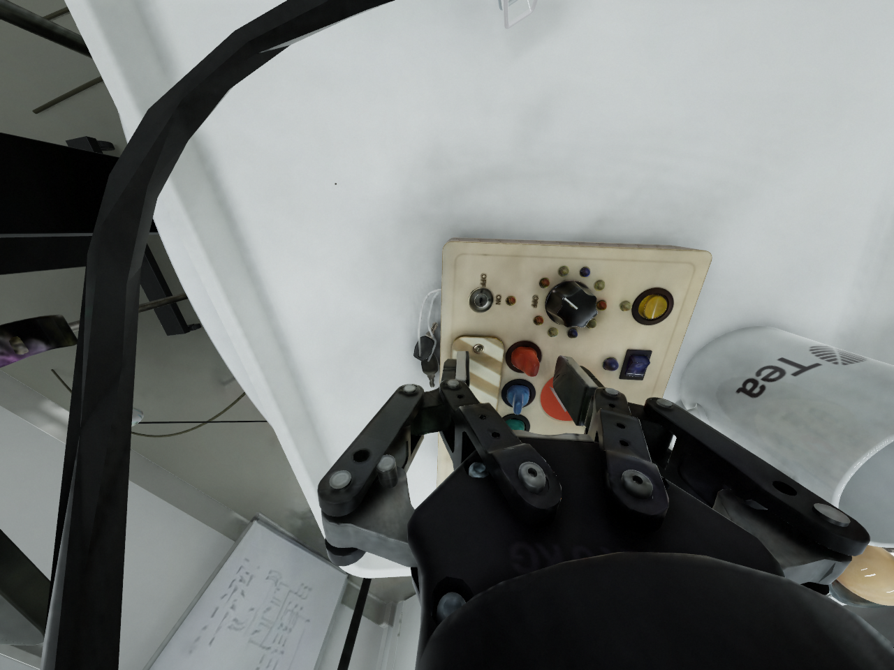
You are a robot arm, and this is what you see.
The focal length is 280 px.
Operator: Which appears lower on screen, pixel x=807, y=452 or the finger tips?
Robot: pixel x=807, y=452
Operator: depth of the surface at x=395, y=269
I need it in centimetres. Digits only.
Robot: 19.7
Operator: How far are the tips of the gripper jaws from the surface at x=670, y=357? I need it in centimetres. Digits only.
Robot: 10.4
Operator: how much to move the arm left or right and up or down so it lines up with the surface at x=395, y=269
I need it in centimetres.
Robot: left 7.6, up 5.1
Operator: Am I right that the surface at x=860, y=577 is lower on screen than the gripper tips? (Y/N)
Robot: Y
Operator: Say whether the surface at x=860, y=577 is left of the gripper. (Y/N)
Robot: N
